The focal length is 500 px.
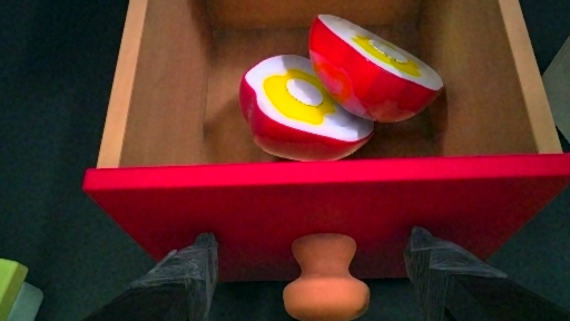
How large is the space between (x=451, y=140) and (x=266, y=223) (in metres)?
0.088

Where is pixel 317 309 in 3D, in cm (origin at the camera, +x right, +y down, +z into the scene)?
(0.9, 3.9, 13.3)

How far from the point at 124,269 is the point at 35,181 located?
6.3 centimetres

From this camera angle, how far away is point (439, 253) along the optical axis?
0.121 metres

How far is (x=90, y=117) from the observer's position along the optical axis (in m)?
0.244

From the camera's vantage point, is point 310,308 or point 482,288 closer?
point 482,288

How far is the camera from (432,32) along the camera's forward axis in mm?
210

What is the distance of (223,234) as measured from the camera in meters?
0.143

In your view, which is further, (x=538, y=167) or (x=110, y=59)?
(x=110, y=59)

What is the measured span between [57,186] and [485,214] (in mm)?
184

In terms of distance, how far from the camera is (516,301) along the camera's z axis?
9.8 centimetres

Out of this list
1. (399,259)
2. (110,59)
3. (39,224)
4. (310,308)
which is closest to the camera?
(310,308)

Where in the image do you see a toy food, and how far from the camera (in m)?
(344, 54), 0.173 m

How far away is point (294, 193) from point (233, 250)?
0.048 meters

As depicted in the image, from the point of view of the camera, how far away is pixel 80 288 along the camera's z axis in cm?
20.5

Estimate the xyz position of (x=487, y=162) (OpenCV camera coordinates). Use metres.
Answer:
(0.045, 0.000, 0.112)

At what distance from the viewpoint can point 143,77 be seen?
0.139m

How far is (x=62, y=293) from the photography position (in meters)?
0.204
